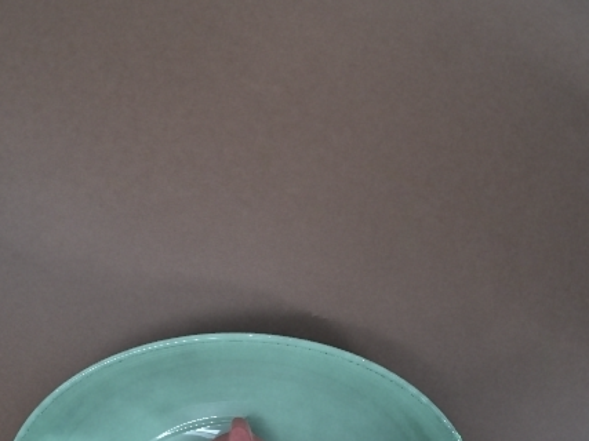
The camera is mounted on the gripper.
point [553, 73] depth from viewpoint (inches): 7.6
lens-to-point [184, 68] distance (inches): 6.8
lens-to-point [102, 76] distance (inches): 6.6
